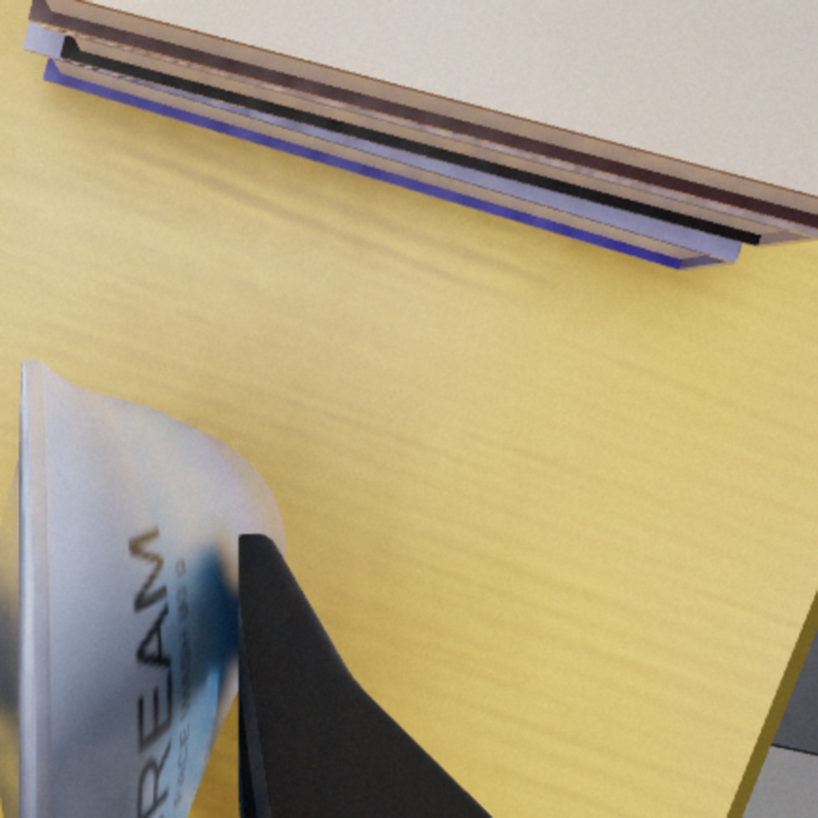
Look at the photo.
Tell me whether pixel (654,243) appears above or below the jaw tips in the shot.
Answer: above
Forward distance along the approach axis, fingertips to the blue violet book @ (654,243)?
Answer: 16.9 cm
